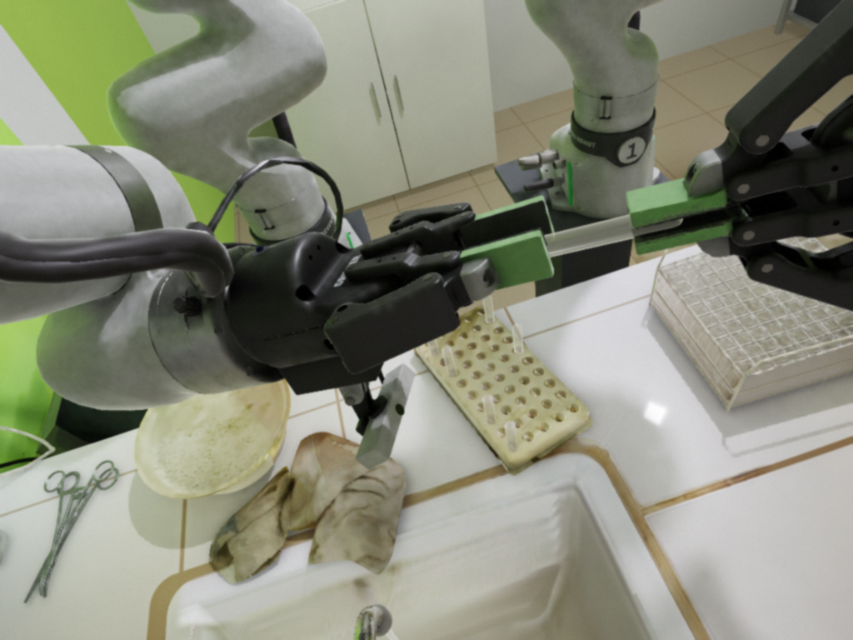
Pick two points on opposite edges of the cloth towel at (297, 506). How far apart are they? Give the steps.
Physical size ≈ 19.4 cm
Edge pixels: (238, 510), (403, 499)
Size in pixels = √((403 − 238)² + (510 − 499)²) = 165 px
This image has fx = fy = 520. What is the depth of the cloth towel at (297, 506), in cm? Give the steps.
Distance = focal length × physical size ÷ size in pixels = 520 × 19.4 ÷ 165 = 61.1 cm
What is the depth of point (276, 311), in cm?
28.0
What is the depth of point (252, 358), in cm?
31.2
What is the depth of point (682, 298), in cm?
61.8
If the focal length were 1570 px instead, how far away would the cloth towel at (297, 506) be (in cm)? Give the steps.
Distance = focal length × physical size ÷ size in pixels = 1570 × 19.4 ÷ 165 = 184.6 cm
